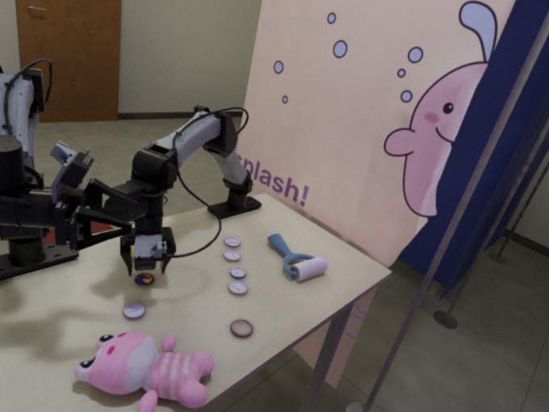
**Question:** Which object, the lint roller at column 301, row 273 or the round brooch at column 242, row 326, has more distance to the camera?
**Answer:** the lint roller

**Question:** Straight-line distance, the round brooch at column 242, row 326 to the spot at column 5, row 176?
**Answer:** roughly 52.4 centimeters

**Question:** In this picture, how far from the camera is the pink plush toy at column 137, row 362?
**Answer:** roughly 61.4 centimeters

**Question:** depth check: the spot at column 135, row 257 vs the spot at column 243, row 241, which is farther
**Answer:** the spot at column 243, row 241

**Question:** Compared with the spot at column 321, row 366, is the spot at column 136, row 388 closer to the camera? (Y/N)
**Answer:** Y

